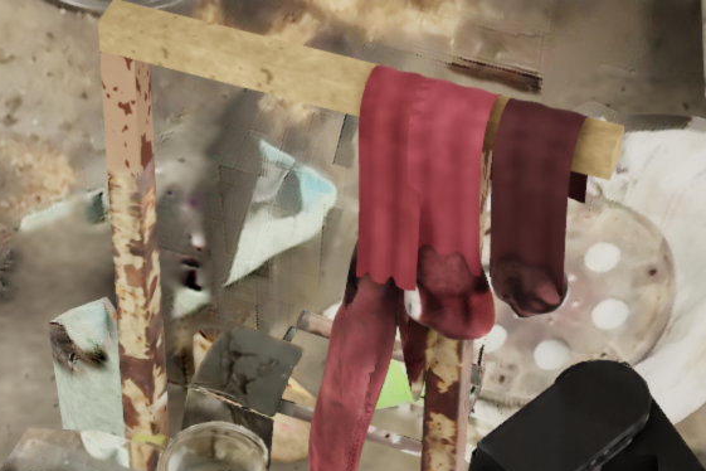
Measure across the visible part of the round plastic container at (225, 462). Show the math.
True size ≈ 11.4 cm
Endpoints: (157, 462), (267, 462)
Size in pixels = 267 − 157 = 110 px
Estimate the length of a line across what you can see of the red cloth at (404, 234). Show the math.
True size ≈ 11.9 cm
Endpoints: (358, 233), (479, 236)
Size in pixels = √((479 − 358)² + (236 − 233)²) = 121 px
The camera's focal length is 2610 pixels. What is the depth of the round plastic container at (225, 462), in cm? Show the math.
Depth = focal length × true size / size in pixels = 2610 × 11.4 / 110 = 270.5 cm
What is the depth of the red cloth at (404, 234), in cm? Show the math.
Depth = focal length × true size / size in pixels = 2610 × 11.9 / 121 = 256.7 cm
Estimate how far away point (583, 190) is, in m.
2.400
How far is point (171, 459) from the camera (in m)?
2.713
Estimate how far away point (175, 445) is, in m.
2.713
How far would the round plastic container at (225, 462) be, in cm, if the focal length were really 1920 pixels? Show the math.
Depth = focal length × true size / size in pixels = 1920 × 11.4 / 110 = 199.0 cm
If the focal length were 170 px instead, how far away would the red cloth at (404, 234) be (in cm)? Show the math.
Depth = focal length × true size / size in pixels = 170 × 11.9 / 121 = 16.7 cm
